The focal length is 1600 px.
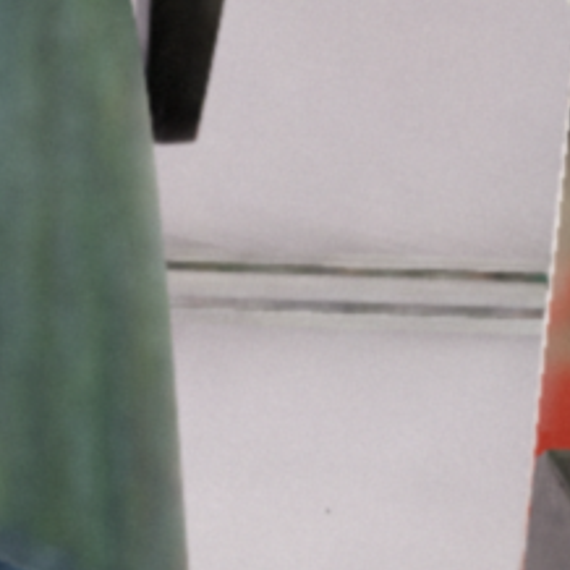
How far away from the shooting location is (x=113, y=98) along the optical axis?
137 millimetres

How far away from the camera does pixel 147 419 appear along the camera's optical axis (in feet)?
0.399

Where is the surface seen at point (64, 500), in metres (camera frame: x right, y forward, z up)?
(-0.015, 0.106, -0.014)

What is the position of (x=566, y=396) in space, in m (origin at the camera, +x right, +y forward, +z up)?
(0.069, 0.396, -0.027)

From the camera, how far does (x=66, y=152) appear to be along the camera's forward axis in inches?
4.92

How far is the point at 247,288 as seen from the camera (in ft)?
2.812

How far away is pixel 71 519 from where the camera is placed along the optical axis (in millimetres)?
106

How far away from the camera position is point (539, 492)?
137 millimetres

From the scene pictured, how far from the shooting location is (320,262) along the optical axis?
2.862ft

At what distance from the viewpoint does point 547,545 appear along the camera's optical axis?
0.134 m

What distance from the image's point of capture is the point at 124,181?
5.23 inches
